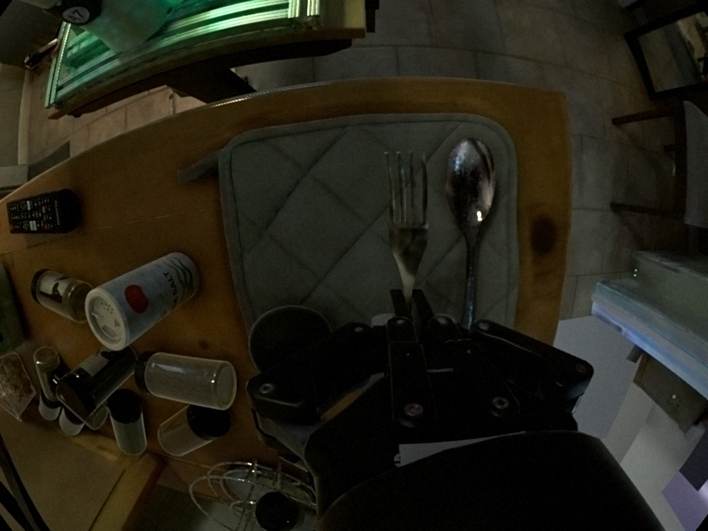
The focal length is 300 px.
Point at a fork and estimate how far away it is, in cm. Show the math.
Position in the image: (401, 245)
Opposite edges: (387, 233), (427, 231)
Apparent span = sqrt((427 - 387)^2 + (233 - 231)^2) = 40 px
Actual span: about 2.2 cm
Distance = focal length * actual span / apparent span = 300 * 2.2 / 40 = 16.5 cm
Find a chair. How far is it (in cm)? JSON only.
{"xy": [685, 209], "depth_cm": 55.9}
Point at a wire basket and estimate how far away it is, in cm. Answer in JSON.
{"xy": [258, 480], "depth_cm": 27.8}
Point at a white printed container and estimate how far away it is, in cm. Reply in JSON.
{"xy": [168, 289], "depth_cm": 17.7}
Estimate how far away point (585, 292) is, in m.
1.10
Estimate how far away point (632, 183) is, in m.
0.95
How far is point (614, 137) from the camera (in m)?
0.91
